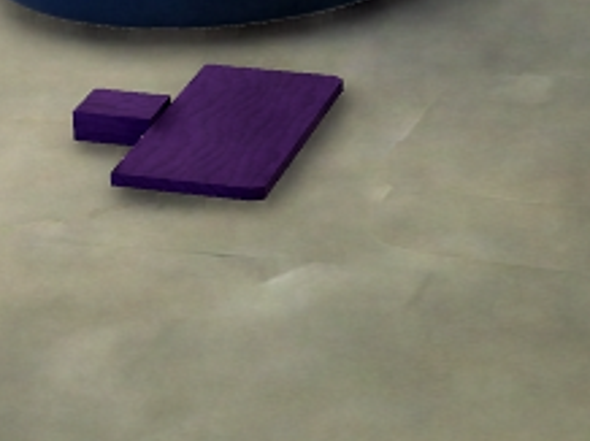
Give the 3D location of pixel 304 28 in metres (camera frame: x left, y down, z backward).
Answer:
(-0.005, -0.093, -1.180)

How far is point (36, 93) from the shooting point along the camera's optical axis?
1124 mm

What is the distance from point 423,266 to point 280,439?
0.14 meters

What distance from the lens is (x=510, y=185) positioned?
3.244ft

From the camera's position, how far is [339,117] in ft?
3.51

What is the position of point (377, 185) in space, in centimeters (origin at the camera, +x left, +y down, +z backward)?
(-3.4, -1.4, -99.8)

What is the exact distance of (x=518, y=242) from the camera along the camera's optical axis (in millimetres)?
938

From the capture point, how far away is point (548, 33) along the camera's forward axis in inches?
45.22

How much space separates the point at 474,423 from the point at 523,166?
218 mm

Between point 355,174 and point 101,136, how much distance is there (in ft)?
0.39

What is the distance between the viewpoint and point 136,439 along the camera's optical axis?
81.5 centimetres

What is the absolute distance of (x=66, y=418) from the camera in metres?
0.83

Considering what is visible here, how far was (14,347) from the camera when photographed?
884 millimetres

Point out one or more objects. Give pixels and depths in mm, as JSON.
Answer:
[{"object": "purple t-shaped board", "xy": [234, 112], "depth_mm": 1061}]
